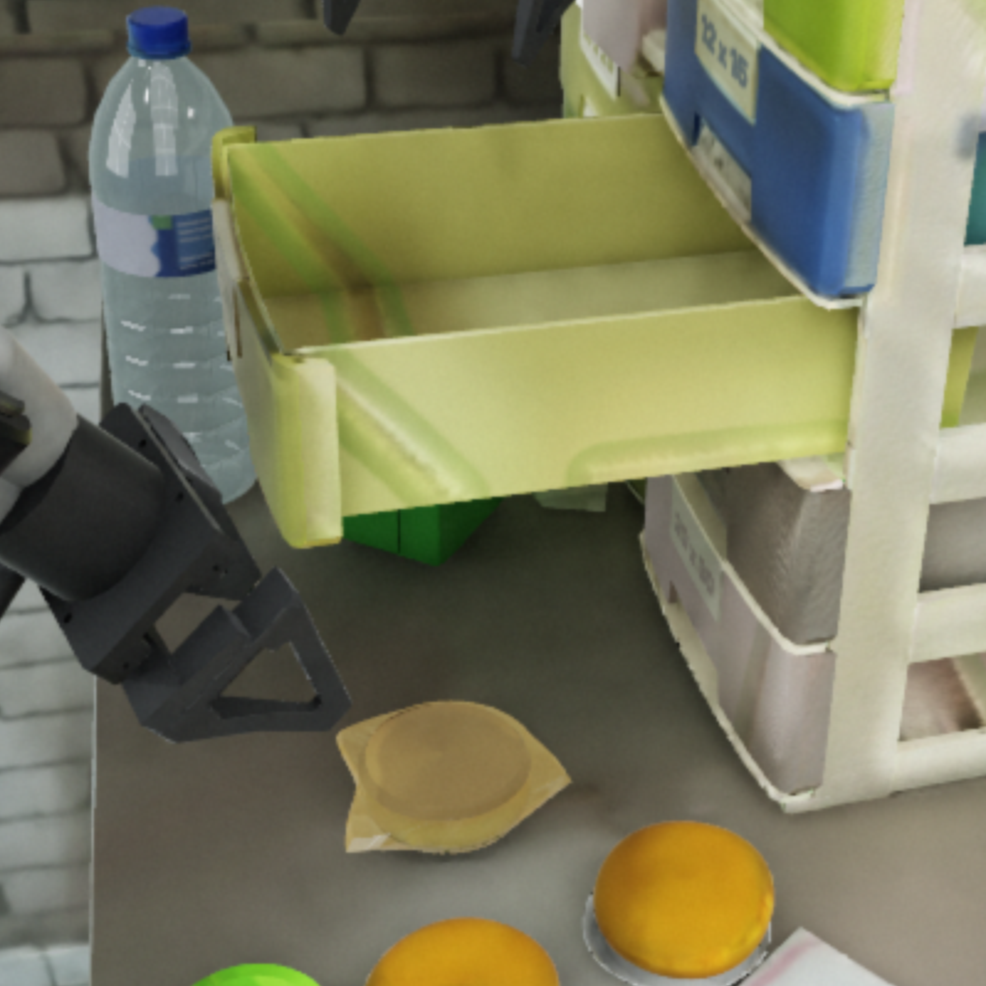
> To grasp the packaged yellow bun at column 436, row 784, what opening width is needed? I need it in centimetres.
approx. 10.2cm
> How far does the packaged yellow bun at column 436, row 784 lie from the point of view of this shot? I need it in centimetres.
approx. 98.4cm
